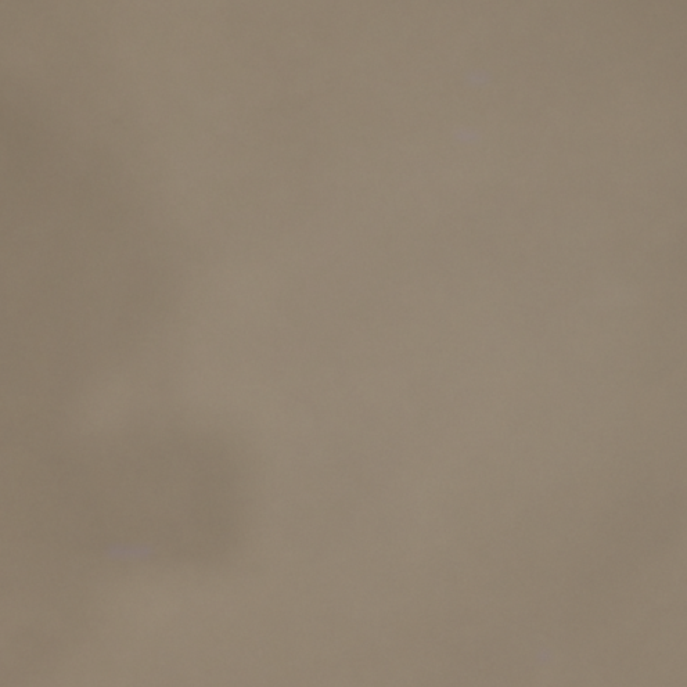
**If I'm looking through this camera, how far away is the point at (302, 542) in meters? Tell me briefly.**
It's 0.328 m away.

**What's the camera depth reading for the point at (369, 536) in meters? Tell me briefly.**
The point at (369, 536) sits about 0.329 m away.

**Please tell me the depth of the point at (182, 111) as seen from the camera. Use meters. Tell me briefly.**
Roughly 0.320 m from the viewpoint.

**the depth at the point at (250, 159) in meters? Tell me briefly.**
It's 0.321 m away.

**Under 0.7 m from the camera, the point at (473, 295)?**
yes

